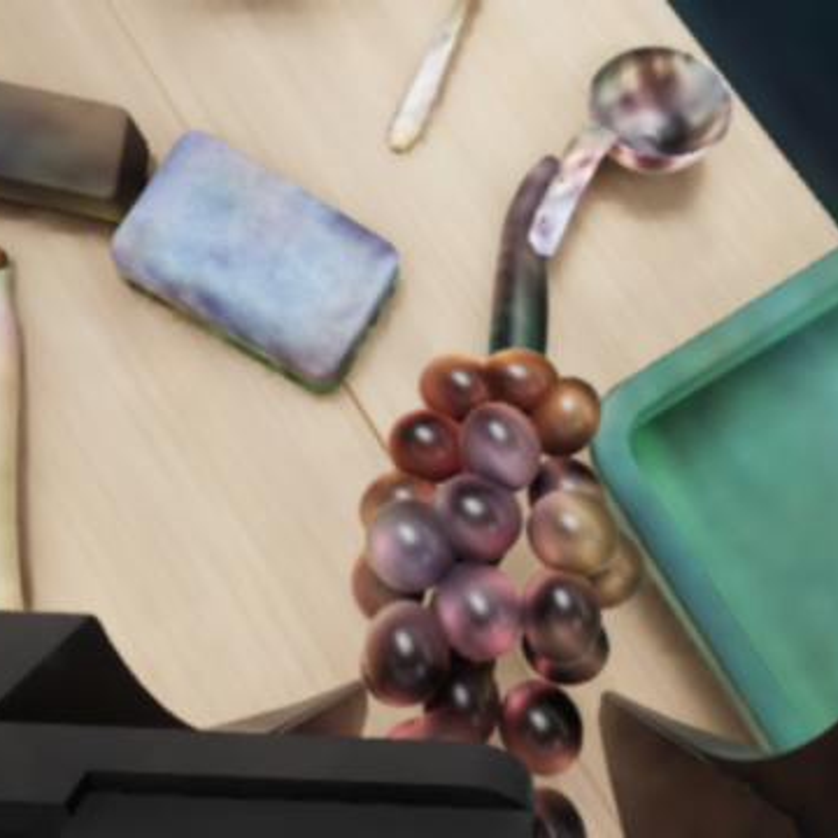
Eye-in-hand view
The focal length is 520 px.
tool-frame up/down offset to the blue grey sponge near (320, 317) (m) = 0.080 up
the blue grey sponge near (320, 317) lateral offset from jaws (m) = 0.075 to the left
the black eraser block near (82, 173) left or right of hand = left
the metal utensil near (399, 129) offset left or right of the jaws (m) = 0.048 to the left
